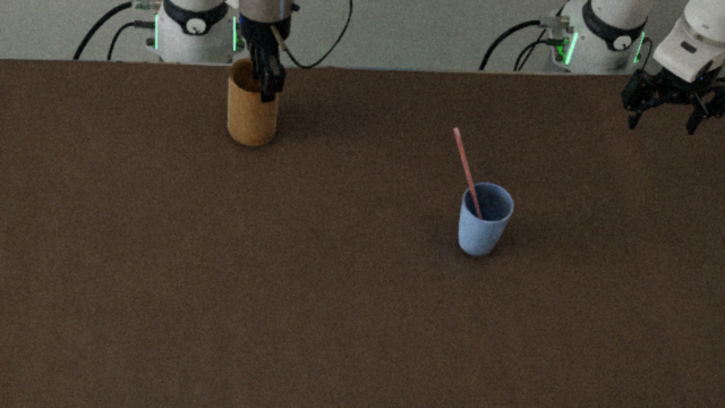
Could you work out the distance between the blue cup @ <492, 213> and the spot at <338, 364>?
36 centimeters
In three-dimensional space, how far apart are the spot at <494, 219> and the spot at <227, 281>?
43 centimeters
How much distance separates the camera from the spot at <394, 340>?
152 centimeters
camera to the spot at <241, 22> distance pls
148 centimeters
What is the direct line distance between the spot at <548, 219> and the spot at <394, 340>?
36 centimeters
